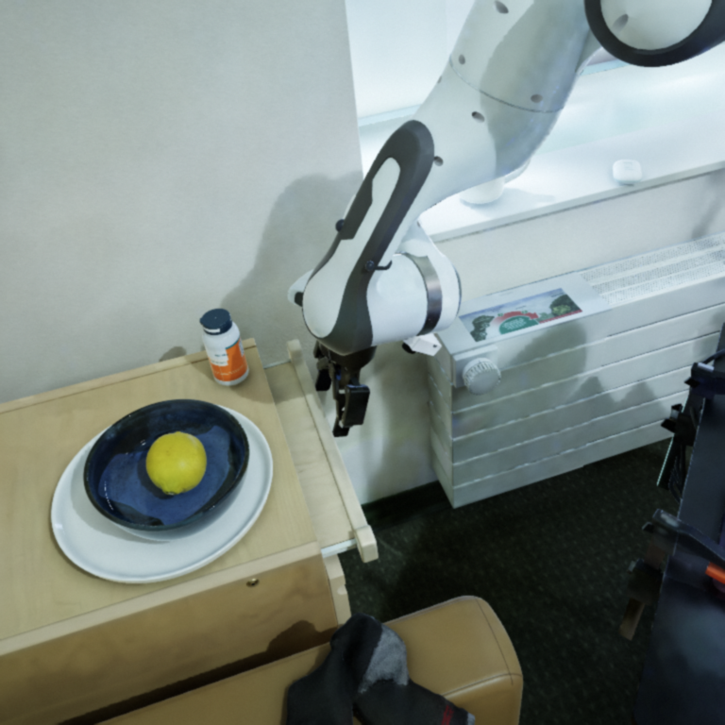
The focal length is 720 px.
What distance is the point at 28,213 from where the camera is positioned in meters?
0.95

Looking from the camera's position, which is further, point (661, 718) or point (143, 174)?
point (143, 174)

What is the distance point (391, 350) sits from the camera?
1.31 meters

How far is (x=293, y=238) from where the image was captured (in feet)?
3.60

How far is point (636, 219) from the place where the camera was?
51.02 inches

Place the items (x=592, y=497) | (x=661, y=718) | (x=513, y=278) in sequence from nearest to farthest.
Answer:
(x=661, y=718) → (x=513, y=278) → (x=592, y=497)

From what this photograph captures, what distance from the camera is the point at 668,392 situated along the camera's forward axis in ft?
4.78

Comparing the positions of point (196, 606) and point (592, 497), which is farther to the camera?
point (592, 497)

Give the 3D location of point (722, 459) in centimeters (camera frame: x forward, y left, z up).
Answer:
(83.2, -41.8, -11.2)

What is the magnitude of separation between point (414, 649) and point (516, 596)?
834 millimetres

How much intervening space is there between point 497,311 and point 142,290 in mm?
597

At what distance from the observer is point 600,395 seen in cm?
139.1

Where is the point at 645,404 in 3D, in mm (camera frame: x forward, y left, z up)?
(1459, -576, -86)

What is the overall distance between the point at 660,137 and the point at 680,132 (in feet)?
0.14

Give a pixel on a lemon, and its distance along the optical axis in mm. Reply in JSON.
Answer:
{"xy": [180, 452], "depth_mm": 815}

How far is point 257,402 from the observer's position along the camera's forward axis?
38.44 inches

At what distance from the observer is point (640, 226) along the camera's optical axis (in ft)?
4.29

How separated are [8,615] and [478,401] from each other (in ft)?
2.66
